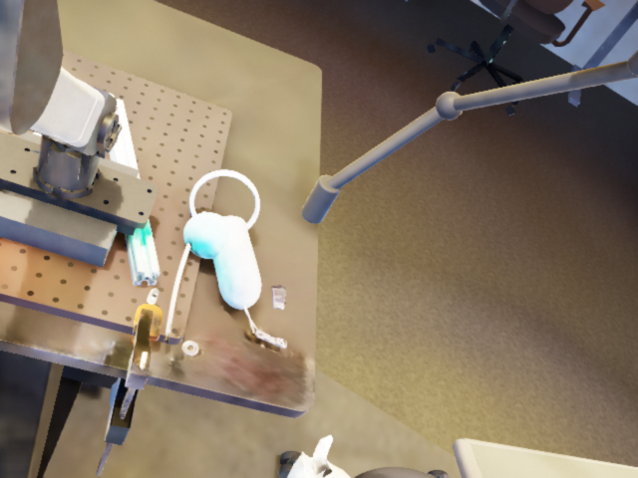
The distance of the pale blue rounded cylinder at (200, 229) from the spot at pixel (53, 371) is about 25.6 centimeters.
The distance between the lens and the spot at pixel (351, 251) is 218.2 centimeters.
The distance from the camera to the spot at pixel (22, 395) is 78.3 centimeters.
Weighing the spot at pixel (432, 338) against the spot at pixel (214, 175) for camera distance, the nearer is the spot at pixel (214, 175).
